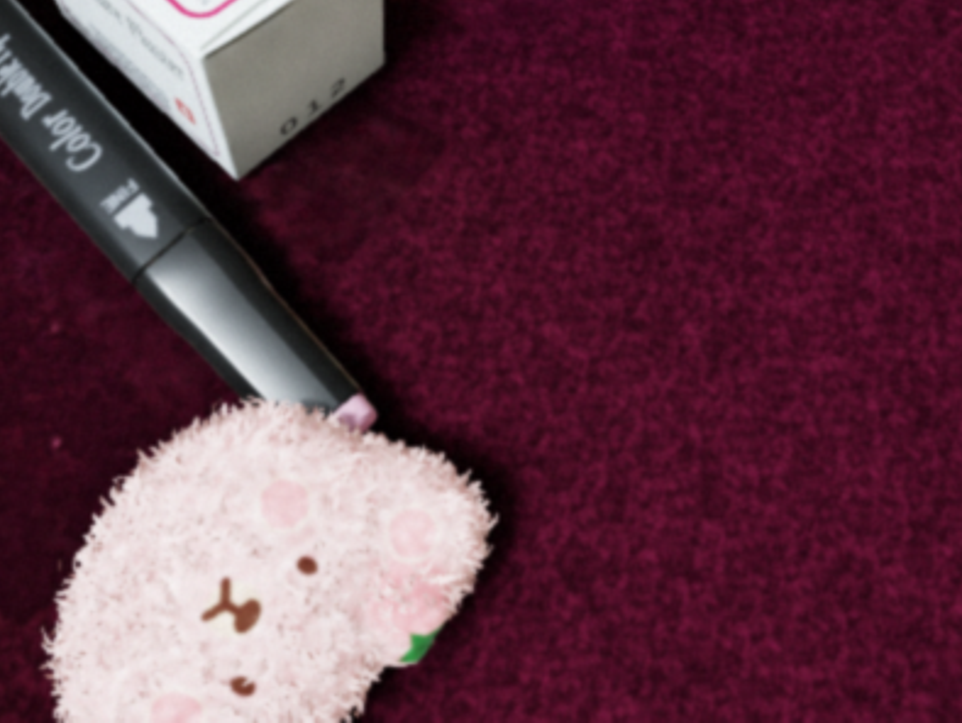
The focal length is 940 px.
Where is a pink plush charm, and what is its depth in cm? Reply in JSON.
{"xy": [257, 621], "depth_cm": 11.1}
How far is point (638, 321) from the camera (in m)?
0.155
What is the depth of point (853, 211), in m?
0.166
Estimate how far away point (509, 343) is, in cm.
15.2
